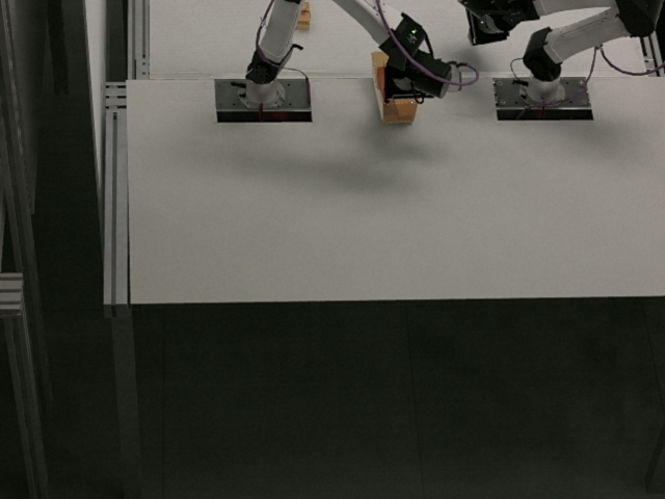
<question>How much distance separates the camera from the surface at (17, 261) (m)? Tell me briefly.</question>
<answer>The depth is 3.86 m.</answer>
<question>Report the depth value at the surface at (154, 184). Report lengths in m. Tell me briefly.</question>
<answer>Maybe 3.77 m.</answer>
<question>Estimate depth: the surface at (165, 495). Report lengths in m. Tell me briefly.</question>
<answer>Approximately 4.19 m.</answer>
<question>How far does the surface at (404, 363) lie from the point of view of this shot (m)? Tell me briefly.</question>
<answer>I'd say 4.46 m.</answer>
